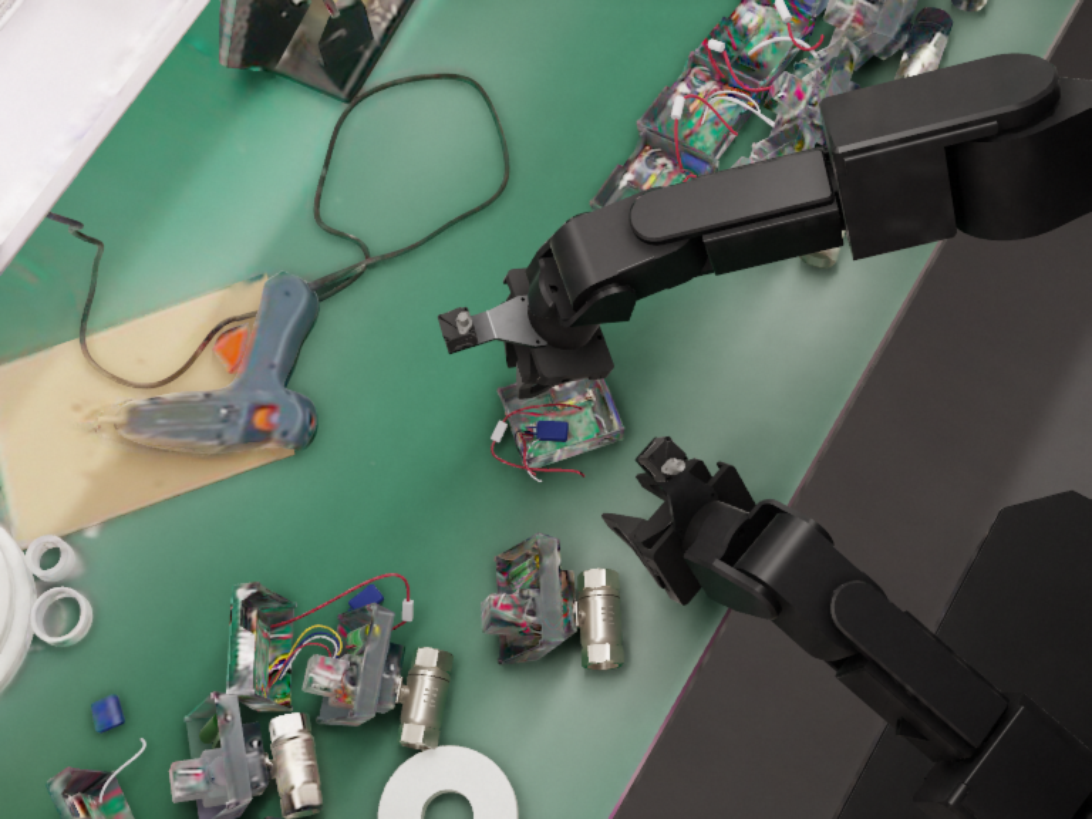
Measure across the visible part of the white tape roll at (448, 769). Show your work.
True size: about 10.0 cm
Opposite edges: (386, 782), (510, 782)
Apparent size = 510 - 386 = 124 px
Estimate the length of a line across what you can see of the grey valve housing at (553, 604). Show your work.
True size: about 9.1 cm
Opposite edges: (551, 651), (557, 537)
Apparent size = sqrt((557 - 551)^2 + (651 - 537)^2) = 114 px
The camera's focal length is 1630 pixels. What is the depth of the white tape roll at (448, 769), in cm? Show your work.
Distance from the camera = focal length * true size / apparent size = 1630 * 10.0 / 124 = 131.5 cm
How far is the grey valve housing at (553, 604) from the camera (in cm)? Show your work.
Distance from the camera = focal length * true size / apparent size = 1630 * 9.1 / 114 = 130.1 cm
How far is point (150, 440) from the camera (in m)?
1.431
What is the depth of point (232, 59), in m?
1.533
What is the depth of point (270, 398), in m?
1.424
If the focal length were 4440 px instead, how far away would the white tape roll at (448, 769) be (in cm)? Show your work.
Distance from the camera = focal length * true size / apparent size = 4440 * 10.0 / 124 = 358.1 cm
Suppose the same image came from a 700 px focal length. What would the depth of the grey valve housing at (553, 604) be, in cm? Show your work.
Distance from the camera = focal length * true size / apparent size = 700 * 9.1 / 114 = 55.9 cm
